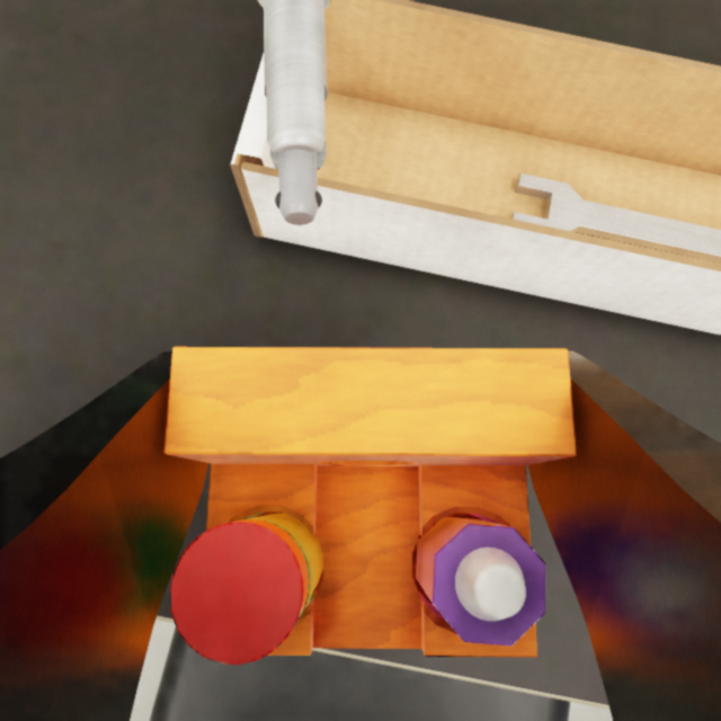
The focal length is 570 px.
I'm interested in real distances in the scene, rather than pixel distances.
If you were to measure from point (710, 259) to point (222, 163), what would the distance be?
18.8 cm

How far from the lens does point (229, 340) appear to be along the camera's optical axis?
204 millimetres

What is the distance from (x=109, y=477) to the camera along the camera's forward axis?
2.70 inches

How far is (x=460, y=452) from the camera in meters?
0.08

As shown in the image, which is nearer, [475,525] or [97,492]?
[97,492]

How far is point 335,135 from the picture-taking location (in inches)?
8.65

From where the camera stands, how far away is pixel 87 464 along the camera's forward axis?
63 mm

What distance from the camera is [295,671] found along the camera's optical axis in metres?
0.68

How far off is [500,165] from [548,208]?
2.5 centimetres

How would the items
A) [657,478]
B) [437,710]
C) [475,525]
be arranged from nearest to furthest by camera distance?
1. [657,478]
2. [475,525]
3. [437,710]

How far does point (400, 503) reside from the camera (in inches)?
4.35

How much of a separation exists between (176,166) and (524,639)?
0.648 feet

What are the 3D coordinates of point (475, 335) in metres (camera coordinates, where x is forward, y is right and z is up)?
(0.208, 0.042, 0.009)

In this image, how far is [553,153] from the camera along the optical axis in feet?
0.73

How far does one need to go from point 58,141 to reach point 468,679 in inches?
9.53

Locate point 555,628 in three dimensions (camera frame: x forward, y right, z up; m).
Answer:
(0.186, 0.064, -0.088)

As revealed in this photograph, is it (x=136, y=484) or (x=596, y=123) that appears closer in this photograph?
(x=136, y=484)

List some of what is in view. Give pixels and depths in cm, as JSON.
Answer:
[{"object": "purple container", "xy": [506, 603], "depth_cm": 7.9}, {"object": "red cylinder", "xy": [251, 587], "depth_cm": 7.6}]
